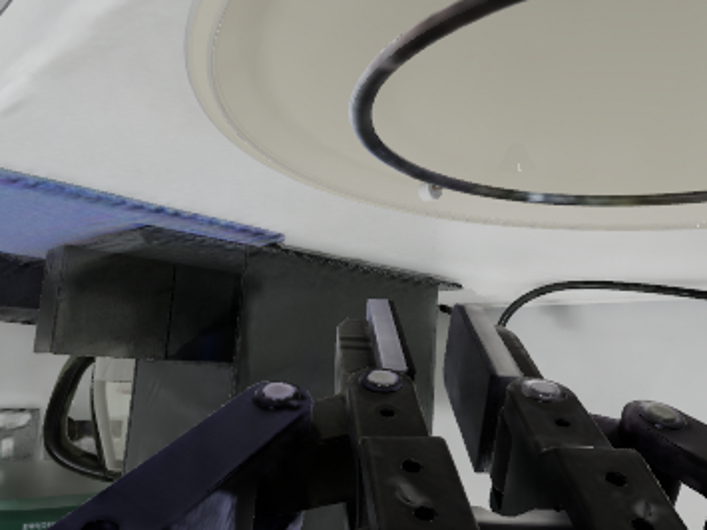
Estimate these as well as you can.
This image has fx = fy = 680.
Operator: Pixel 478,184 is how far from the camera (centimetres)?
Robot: 27.2 centimetres
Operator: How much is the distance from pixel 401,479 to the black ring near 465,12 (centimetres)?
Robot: 9.6 centimetres
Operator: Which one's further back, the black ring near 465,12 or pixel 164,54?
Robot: Pixel 164,54
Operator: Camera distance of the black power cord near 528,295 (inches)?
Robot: 23.5 inches
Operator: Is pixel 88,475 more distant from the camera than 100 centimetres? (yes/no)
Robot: No
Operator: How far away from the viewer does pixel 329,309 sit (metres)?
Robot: 0.503 metres
